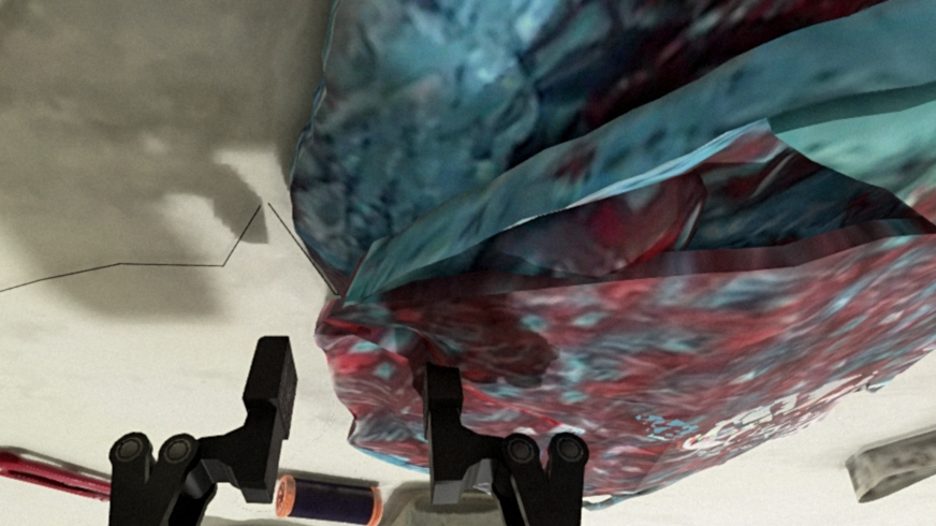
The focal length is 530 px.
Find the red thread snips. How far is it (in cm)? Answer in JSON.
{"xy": [8, 466], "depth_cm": 25.3}
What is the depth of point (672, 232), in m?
0.088
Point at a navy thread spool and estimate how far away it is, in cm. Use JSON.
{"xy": [311, 501], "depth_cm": 28.2}
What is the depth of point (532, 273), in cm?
9.4
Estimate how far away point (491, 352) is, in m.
0.111
